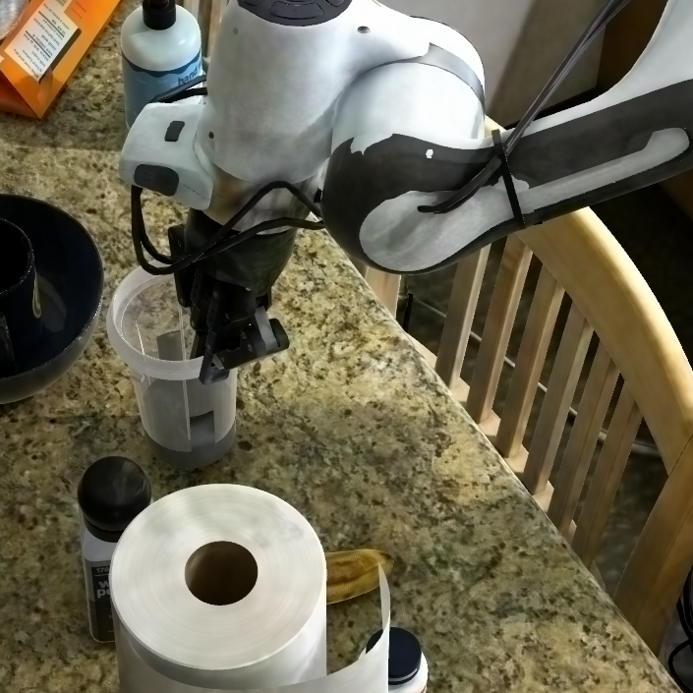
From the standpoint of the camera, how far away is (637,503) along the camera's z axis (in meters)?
3.061

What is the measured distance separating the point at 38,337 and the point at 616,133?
0.663 m

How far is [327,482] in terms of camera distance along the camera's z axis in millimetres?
1903

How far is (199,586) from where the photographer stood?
1569 millimetres

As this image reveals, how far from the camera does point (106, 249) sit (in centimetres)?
203.7

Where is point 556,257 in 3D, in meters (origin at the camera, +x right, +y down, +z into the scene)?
(0.173, -0.073, 2.007)

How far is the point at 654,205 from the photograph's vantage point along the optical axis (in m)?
3.356

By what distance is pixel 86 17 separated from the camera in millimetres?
2172

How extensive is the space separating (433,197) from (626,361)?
0.519 m

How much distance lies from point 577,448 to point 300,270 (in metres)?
0.282

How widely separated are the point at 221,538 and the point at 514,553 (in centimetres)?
39.1

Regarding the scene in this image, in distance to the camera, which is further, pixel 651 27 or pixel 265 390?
pixel 651 27

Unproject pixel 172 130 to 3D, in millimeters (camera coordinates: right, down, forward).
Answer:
(-115, -142, 1608)

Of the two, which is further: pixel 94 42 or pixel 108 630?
pixel 94 42

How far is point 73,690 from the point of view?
1787 mm

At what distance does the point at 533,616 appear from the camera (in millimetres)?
1835

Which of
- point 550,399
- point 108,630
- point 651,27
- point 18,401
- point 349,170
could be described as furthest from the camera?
point 651,27
